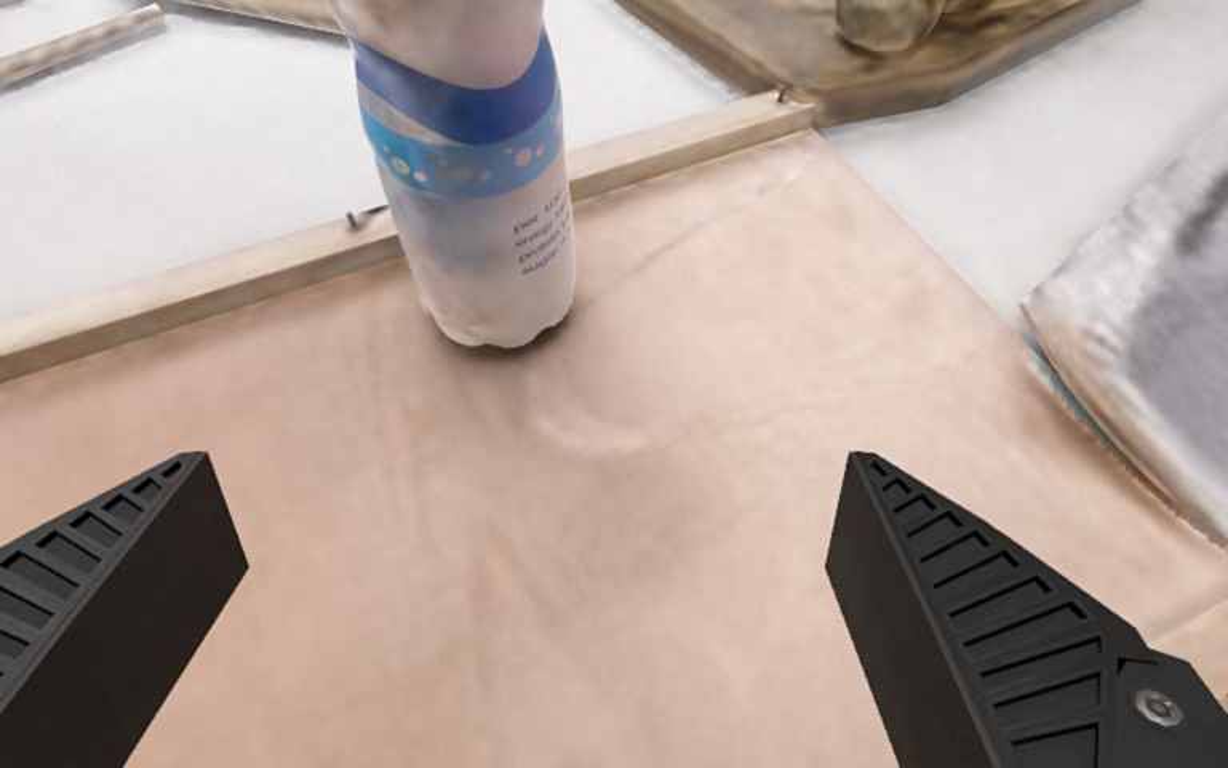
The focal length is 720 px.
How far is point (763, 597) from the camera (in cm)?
23.3
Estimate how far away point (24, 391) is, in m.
0.281
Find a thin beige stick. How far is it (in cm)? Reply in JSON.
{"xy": [83, 40], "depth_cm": 40.8}
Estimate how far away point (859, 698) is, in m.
0.216
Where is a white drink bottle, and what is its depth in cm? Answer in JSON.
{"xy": [470, 130], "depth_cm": 20.0}
